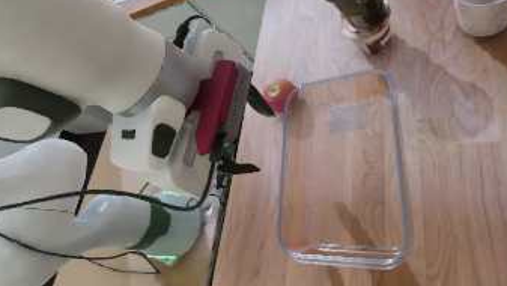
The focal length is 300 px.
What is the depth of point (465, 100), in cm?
45.2
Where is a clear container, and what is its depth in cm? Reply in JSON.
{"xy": [346, 124], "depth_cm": 53.1}
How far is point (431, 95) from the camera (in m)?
0.48
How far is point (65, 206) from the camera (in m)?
0.52
